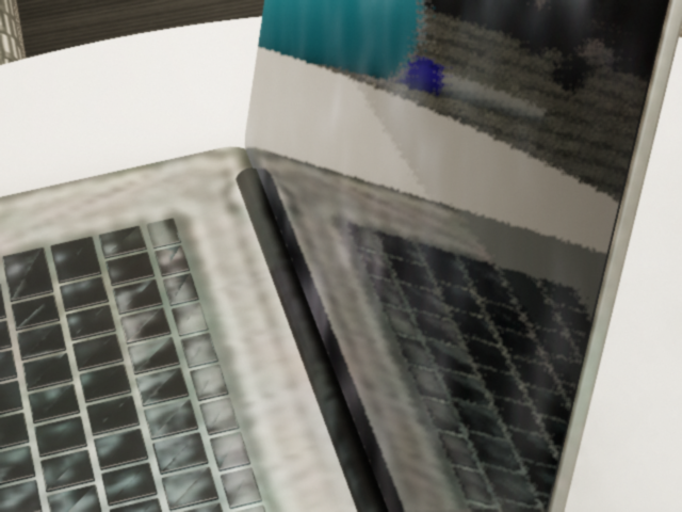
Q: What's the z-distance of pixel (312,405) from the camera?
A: Looks like 0.744 meters.
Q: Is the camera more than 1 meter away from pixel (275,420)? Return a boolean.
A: false
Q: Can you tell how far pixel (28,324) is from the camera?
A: 0.802 meters, roughly.
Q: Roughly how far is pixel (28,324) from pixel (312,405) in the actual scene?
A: I get 0.115 meters.
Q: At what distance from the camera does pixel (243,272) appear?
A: 0.813 meters.
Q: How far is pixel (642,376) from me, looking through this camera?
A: About 0.753 meters.
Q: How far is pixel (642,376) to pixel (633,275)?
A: approx 0.057 meters
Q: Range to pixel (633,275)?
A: 0.800 meters, roughly.
